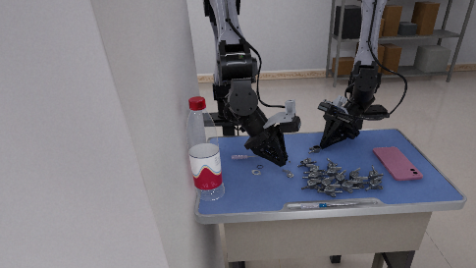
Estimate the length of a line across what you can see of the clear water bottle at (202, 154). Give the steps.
Actual size ~ 6.2 cm
Edge pixels: (189, 156), (219, 152)
Apparent size = sqrt((219 - 189)**2 + (156 - 152)**2) = 30 px
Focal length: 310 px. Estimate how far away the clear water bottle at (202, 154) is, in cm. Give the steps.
Depth = focal length * actual size / apparent size = 310 * 6.2 / 30 = 64.1 cm
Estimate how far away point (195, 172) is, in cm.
66.2
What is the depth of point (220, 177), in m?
0.687
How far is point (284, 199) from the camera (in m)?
0.704
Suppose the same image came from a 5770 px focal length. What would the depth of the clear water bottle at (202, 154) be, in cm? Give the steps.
Depth = focal length * actual size / apparent size = 5770 * 6.2 / 30 = 1192.5 cm
